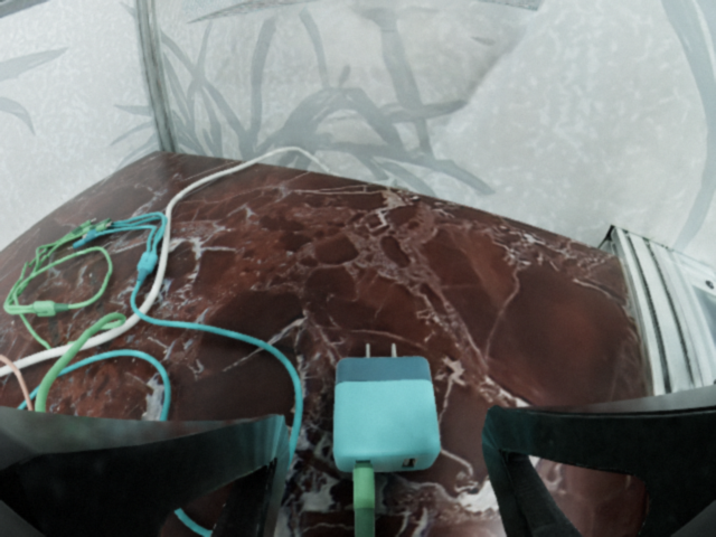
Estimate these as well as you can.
**Question:** Does the direction the gripper faces take it within 3 cm of the smaller teal plug at (399, 425)?
A. No B. Yes
**Answer:** B

**Question:** If the end effector should aim straight at the white power strip cord at (145, 304), what in-plane move is needed?
A. right by 15.3 cm and down by 2.3 cm B. right by 15.3 cm and up by 2.3 cm C. left by 15.3 cm and up by 2.3 cm D. left by 15.3 cm and down by 2.3 cm
**Answer:** C

**Question:** Tell me if the teal cable at (91, 235) is further right than the fingers.
A. No B. Yes
**Answer:** A

**Question:** Should you shift left or right to be lined up with the green cable at (53, 307)?
A. left B. right
**Answer:** A

**Question:** What's the approach distance from the fingertips to the white power strip cord at (145, 304)?
A. 2.3 cm B. 5.0 cm C. 10.6 cm D. 22.6 cm
**Answer:** C

